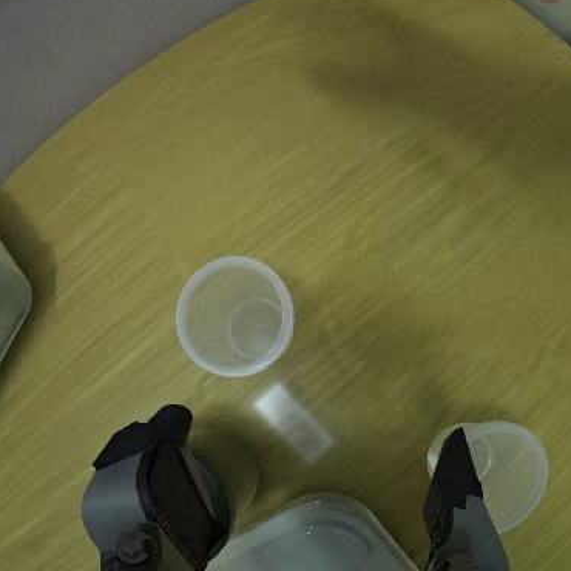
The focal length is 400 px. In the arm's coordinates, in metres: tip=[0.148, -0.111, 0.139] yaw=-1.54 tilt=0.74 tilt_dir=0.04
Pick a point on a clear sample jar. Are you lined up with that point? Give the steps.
Clear sample jar: pixel (232, 337)
Where the gripper would land if lowered straight down: (331, 410)
Offset right in the image ≈ -0.044 m
Offset up in the image ≈ 0.037 m
Image right, in the arm's axes = (cos(yaw), sin(yaw)) = (cos(-1.54), sin(-1.54)) = (0.031, -1.000)
Image up, in the arm's axes = (-sin(yaw), cos(yaw)) = (1.000, 0.031)
Move = offset right * image right + offset up * image up = -0.044 * (0.031, -1.000) + 0.037 * (1.000, 0.031) = (0.036, 0.045) m
Target = tip + move = (0.148, -0.111) + (0.036, 0.045) = (0.184, -0.066) m
Length of the move = sqrt(0.036^2 + 0.045^2) = 0.058 m
Lined up (within 0.02 m)? 0.058 >= 0.02, so no
